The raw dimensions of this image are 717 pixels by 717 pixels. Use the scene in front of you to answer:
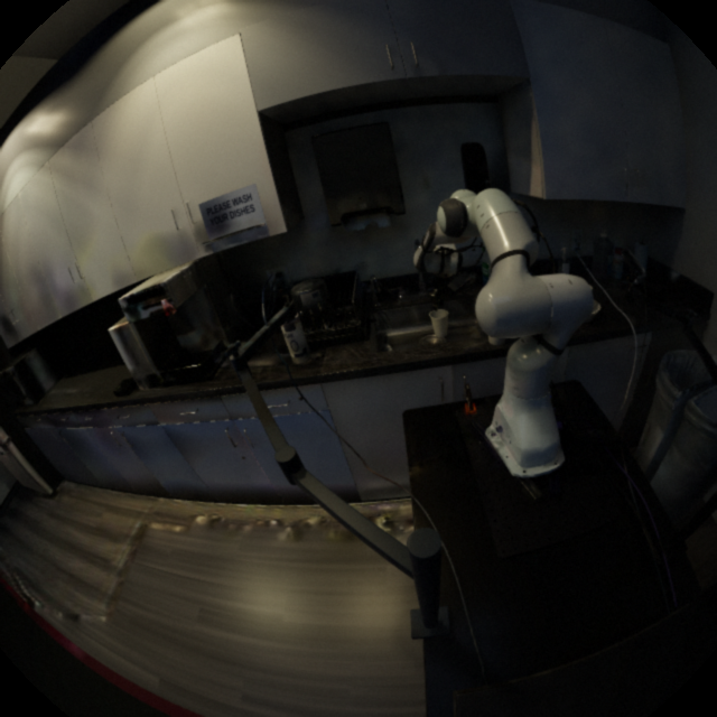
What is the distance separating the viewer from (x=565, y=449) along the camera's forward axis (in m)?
0.659

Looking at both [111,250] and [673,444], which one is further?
[111,250]

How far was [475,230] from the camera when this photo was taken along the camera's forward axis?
0.700 m

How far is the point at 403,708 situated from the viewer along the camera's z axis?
635 millimetres

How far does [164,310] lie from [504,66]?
1546 millimetres

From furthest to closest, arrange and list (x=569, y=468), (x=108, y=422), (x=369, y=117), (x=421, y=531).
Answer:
(x=108, y=422) > (x=369, y=117) > (x=569, y=468) > (x=421, y=531)

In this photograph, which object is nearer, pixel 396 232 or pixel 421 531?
pixel 421 531

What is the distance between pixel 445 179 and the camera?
1254 mm

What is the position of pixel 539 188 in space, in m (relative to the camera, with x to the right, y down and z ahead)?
(0.709, -0.666, 0.981)

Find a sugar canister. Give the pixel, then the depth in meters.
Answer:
[297, 348], 1.141 meters

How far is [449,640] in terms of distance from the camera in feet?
1.272

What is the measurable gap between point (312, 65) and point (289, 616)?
2.146 m

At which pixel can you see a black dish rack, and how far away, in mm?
(345, 283), 1513 mm

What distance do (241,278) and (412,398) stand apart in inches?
42.30

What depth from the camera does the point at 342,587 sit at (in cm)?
114.4

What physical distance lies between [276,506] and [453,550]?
1.297 m

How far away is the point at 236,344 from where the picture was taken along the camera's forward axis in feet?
1.892

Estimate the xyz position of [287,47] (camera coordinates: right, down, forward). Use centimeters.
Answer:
(-24.5, -107.1, 69.9)

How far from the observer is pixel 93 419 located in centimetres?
135.4
